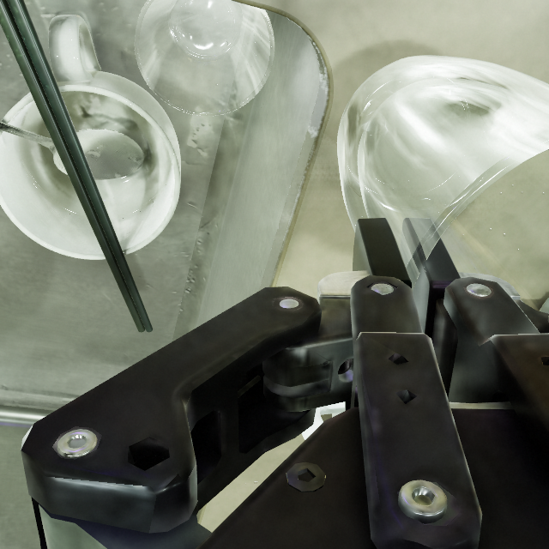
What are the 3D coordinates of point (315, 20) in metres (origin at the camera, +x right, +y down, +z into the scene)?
(0.016, -0.099, 0.253)

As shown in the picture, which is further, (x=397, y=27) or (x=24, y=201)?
(x=24, y=201)

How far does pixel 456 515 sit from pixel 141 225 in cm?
38.0

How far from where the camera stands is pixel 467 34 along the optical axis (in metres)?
0.26

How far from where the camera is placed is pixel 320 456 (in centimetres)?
8.9

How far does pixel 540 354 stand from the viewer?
0.10 meters

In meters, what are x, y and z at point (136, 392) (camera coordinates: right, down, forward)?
(-0.020, 0.017, 0.096)

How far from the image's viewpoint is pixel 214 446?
0.11 metres

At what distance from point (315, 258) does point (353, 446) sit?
0.22 metres

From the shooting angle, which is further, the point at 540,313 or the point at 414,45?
the point at 414,45

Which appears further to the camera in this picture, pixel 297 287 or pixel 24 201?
pixel 24 201

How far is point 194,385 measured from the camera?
0.10 meters

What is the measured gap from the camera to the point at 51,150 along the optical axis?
1.291ft

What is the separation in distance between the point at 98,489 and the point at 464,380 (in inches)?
2.61

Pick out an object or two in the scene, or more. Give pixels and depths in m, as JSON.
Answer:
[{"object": "chopstick", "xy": [5, 17], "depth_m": 0.330}, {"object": "dark chopsticks", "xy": [22, 14], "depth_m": 0.330}]

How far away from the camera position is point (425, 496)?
0.07 m

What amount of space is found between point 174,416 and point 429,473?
0.04 m

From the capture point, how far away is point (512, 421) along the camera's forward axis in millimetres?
95
